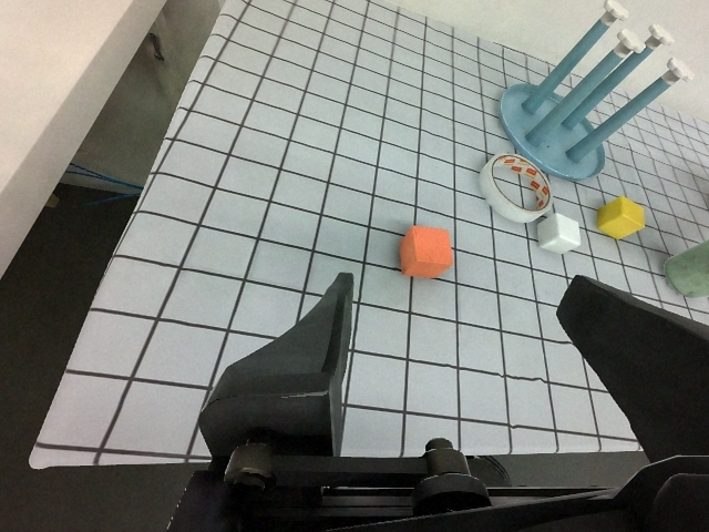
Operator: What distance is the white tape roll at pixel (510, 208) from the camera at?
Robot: About 318 millimetres.
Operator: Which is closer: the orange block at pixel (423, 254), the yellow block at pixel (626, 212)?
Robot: That would be the orange block.
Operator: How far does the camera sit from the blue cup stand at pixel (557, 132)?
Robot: It's 422 millimetres away.
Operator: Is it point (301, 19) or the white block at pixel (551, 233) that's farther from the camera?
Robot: It's point (301, 19).
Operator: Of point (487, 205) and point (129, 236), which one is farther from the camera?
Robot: It would be point (487, 205).
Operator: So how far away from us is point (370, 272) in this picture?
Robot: Looks like 264 millimetres.
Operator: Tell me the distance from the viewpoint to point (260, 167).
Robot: I'd estimate 281 millimetres.
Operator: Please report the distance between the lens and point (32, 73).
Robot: Maybe 248 millimetres.
